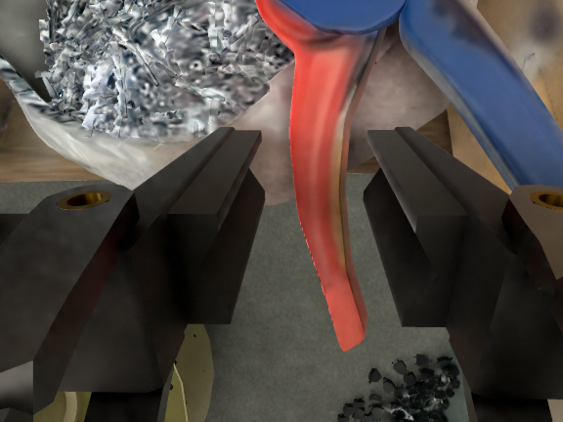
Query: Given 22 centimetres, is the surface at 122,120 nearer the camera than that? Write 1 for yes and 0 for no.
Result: 1
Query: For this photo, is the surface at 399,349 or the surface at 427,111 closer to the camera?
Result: surface at 427,111
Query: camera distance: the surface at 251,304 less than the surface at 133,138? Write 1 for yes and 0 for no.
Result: 0
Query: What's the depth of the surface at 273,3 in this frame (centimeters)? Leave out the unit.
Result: 10.2
